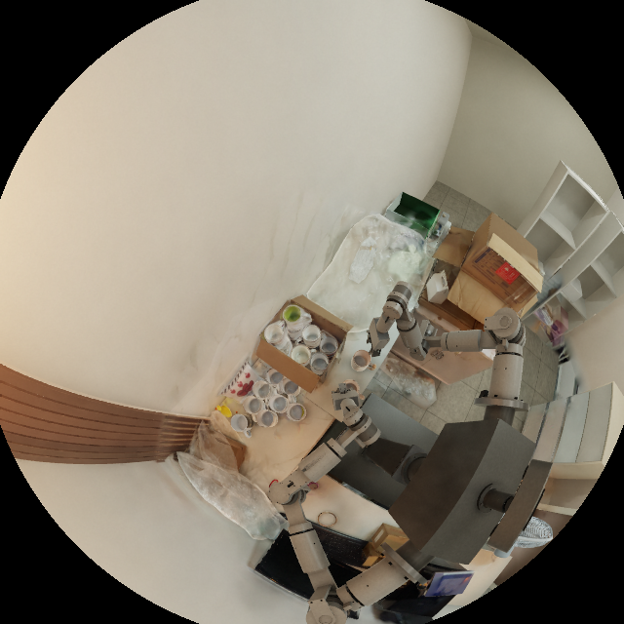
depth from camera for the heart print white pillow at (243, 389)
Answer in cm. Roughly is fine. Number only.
93
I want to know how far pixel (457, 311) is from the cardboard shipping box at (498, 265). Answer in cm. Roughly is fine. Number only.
43
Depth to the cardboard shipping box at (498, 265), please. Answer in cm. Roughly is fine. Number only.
73
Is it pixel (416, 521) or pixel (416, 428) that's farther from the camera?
pixel (416, 428)
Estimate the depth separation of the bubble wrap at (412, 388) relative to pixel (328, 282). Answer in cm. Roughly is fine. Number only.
54
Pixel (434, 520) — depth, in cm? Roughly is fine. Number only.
28
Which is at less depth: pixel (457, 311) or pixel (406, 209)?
pixel (457, 311)
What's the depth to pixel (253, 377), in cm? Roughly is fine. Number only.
96
